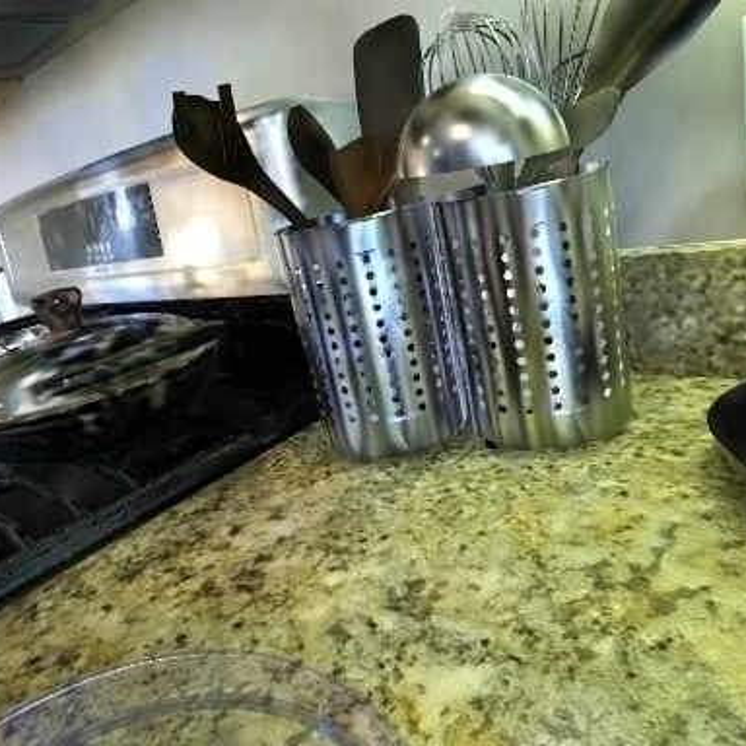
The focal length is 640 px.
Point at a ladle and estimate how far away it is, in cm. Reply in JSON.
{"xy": [451, 119], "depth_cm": 30.3}
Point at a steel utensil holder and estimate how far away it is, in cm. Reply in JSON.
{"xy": [325, 243], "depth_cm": 44.4}
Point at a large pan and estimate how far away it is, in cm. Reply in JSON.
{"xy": [55, 441], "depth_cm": 51.2}
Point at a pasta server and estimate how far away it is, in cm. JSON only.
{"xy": [201, 135], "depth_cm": 50.7}
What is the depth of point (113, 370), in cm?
44.7
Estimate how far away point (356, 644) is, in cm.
31.1
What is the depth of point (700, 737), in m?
0.227
